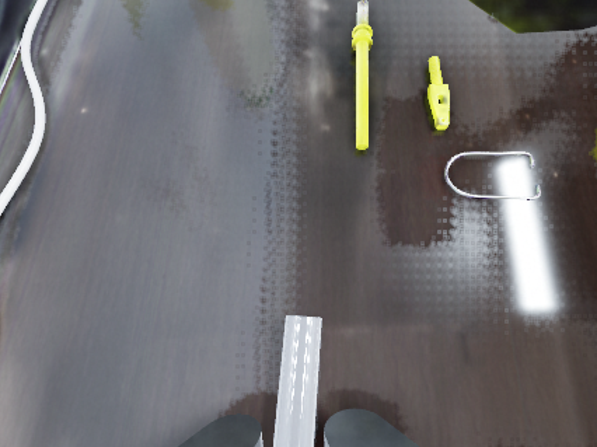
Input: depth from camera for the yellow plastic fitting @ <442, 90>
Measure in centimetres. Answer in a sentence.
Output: The range from the camera to the yellow plastic fitting @ <442, 90> is 20.8 centimetres.
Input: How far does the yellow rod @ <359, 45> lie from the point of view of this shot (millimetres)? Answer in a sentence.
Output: The distance from the camera to the yellow rod @ <359, 45> is 221 millimetres.
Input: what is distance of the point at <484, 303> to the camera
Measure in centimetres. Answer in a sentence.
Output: The point at <484, 303> lies at roughly 17.0 centimetres from the camera.
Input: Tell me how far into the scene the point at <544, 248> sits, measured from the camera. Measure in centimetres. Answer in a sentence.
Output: The point at <544, 248> appears at a camera distance of 17.6 centimetres.
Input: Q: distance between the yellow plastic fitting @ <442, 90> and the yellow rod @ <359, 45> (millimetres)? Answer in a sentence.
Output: As the crow flies, the yellow plastic fitting @ <442, 90> to the yellow rod @ <359, 45> is 65 millimetres.
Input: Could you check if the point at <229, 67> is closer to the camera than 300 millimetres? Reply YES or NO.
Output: YES.
